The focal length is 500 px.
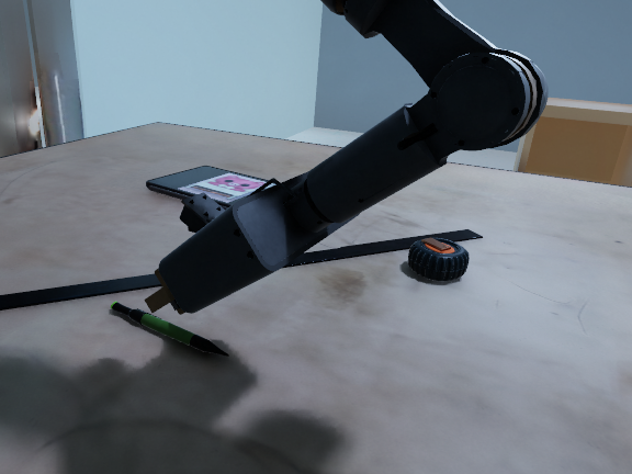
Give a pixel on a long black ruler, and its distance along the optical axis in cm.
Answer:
(108, 284), 55.6 cm

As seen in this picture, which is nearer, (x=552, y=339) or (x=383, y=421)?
(x=383, y=421)

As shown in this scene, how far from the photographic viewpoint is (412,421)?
1.325 feet

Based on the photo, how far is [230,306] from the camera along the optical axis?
1.778 ft

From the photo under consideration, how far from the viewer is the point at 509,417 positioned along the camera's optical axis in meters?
0.420

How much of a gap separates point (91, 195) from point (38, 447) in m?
0.579

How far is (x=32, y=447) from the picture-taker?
342mm

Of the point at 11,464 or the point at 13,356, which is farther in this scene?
the point at 13,356

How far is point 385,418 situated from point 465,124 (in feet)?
0.804

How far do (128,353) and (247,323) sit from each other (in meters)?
0.122

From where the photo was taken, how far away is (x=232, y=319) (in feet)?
1.699

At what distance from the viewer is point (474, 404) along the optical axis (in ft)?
1.413

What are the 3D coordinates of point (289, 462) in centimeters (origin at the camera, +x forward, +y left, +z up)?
(35.3, 1.9, -16.0)

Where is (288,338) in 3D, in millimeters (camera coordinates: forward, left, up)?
(496, 28, -101)

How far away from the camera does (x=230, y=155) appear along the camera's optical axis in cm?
118.3

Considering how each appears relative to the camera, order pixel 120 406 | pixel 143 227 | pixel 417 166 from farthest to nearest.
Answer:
1. pixel 143 227
2. pixel 120 406
3. pixel 417 166

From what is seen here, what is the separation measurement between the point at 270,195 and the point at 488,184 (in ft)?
2.855

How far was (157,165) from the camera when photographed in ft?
3.462
